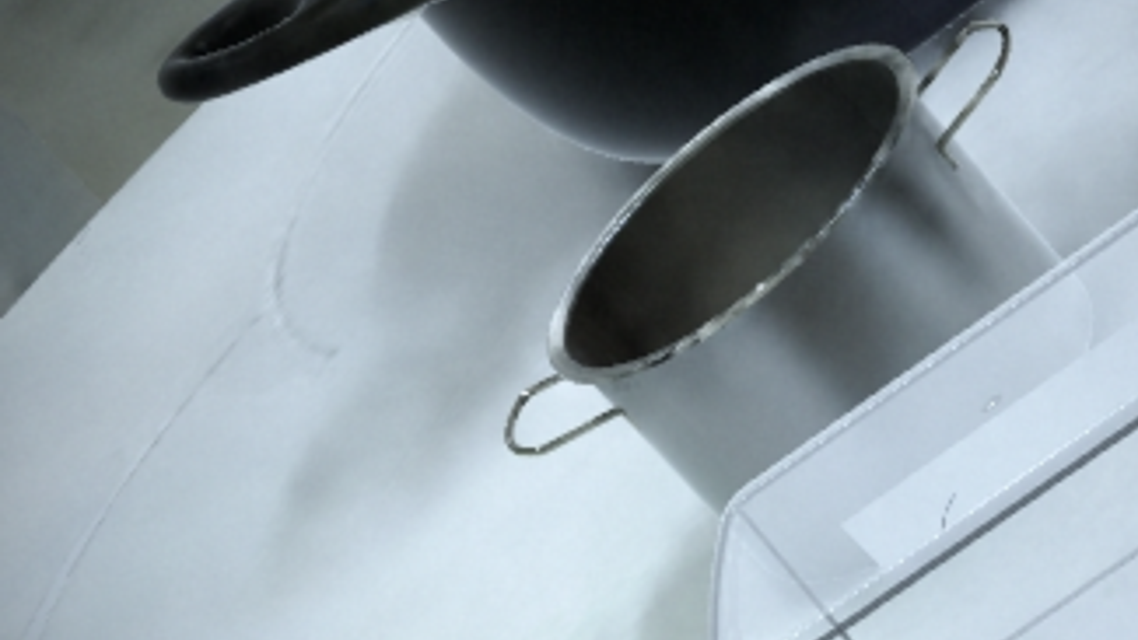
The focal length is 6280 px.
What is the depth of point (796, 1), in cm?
146.6
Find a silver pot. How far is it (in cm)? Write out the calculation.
Position in the image: (758, 299)
Endpoints: (534, 457), (956, 140)
Span in the image = √((956 - 534)² + (457 - 140)²) = 528 px
True span ≈ 10.8 cm
Distance = focal length · true span / span in the image = 6280 · 10.8 / 528 = 128.5 cm
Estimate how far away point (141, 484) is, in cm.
163.0
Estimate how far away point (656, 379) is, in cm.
126.8
